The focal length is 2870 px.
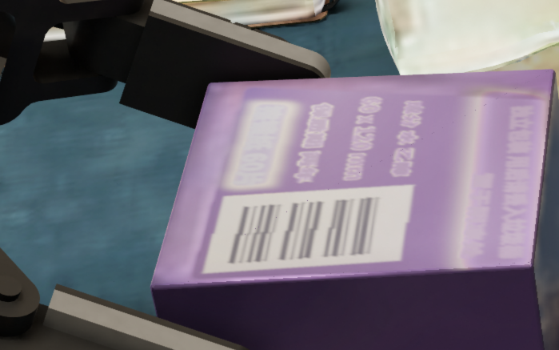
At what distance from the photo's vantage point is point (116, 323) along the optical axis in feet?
1.573

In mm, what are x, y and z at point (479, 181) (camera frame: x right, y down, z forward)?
(36, 1, 512)

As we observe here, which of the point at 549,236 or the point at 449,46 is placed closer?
the point at 549,236

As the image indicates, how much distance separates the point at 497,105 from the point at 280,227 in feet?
0.170

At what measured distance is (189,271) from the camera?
50.1 centimetres

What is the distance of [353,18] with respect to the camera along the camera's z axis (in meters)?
0.750

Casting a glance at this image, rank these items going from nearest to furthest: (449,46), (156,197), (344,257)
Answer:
(344,257), (449,46), (156,197)

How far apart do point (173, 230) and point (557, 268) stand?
0.232ft

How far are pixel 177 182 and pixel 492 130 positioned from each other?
18.7cm

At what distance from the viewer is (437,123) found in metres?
0.531

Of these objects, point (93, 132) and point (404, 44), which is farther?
point (93, 132)

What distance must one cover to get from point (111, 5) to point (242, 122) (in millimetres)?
35

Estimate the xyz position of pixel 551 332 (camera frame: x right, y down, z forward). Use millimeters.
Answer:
(48, 28, 509)

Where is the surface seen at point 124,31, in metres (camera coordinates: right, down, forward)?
(-0.030, -0.028, 0.556)

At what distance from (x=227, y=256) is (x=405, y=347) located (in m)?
0.035

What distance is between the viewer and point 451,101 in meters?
0.537

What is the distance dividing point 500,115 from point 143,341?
90mm

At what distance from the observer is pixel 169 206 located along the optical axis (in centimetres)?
69.4

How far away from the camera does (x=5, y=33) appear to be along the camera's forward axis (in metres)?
0.545

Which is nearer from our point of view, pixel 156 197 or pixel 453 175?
pixel 453 175

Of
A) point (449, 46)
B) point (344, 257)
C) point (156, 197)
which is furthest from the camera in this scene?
point (156, 197)

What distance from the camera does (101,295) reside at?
669 mm

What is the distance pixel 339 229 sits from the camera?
50.6 centimetres
